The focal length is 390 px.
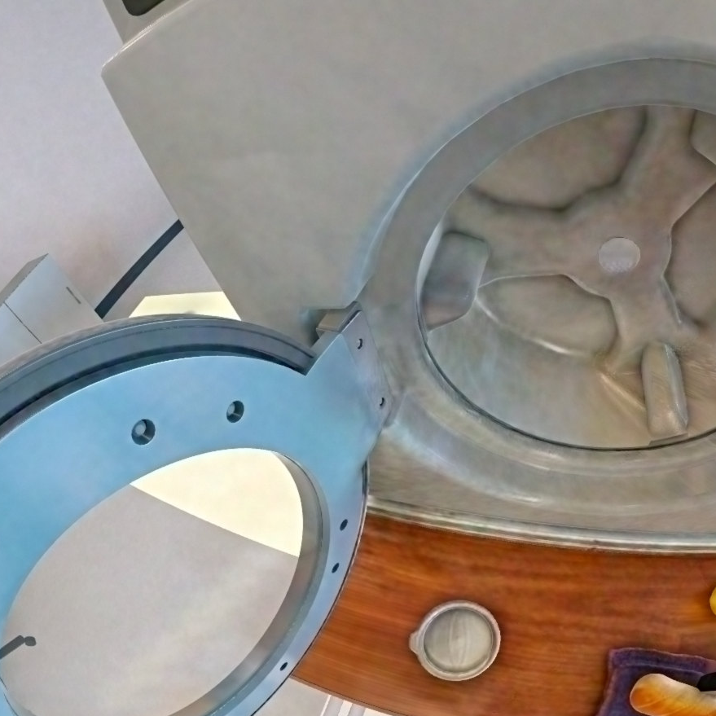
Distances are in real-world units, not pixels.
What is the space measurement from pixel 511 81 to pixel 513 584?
345mm

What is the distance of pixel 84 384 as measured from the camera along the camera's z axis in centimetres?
7.3

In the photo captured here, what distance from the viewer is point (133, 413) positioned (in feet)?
0.28

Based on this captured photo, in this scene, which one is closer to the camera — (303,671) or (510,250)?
(510,250)

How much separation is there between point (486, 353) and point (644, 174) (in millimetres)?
164

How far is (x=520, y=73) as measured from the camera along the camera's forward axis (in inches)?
2.63

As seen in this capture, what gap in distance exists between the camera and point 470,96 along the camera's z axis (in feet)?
0.25

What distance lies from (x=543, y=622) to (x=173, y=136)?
1.285 feet

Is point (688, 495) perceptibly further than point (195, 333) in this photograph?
Yes

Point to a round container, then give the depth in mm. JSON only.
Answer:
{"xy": [452, 630], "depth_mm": 247}

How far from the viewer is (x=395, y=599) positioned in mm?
296

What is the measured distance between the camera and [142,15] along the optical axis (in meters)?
0.08

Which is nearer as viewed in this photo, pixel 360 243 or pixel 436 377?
pixel 360 243

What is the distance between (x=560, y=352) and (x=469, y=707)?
12.01 inches

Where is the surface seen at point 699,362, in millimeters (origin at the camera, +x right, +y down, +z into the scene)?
(254, 0, 210)

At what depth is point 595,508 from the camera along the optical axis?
8.91 inches

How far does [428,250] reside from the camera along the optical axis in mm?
191

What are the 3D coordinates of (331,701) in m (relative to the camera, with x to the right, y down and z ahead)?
(-0.022, 0.311, 0.254)
